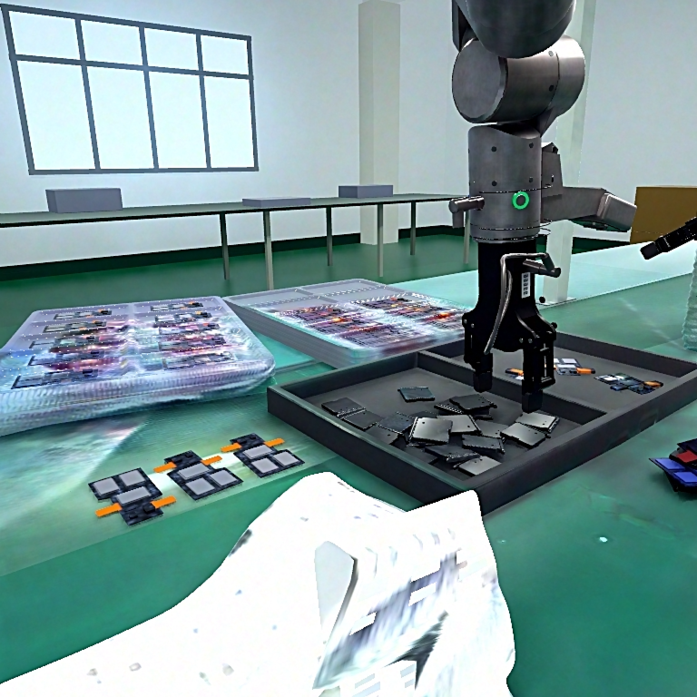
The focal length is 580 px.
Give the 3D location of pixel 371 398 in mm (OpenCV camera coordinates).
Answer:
(29, 64, 732)

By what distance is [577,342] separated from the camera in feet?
2.948

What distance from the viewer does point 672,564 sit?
436 millimetres

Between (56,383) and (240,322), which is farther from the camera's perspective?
(240,322)

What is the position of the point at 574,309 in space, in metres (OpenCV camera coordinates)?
(0.474, -0.083, 1.219)

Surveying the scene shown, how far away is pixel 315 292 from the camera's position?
4.132 ft

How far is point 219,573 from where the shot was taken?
1.364 feet

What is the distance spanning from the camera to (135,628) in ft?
1.232

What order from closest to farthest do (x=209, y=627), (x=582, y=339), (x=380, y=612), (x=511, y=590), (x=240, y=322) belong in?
(x=380, y=612)
(x=209, y=627)
(x=511, y=590)
(x=582, y=339)
(x=240, y=322)

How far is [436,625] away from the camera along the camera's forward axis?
0.861 ft

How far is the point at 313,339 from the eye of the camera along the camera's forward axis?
0.915m

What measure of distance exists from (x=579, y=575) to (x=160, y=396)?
0.524 metres

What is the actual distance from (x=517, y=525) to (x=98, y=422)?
0.496 m

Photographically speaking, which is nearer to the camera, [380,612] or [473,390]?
[380,612]

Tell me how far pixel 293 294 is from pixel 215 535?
813 millimetres

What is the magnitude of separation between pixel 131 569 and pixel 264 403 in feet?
1.084

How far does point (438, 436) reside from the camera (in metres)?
0.601
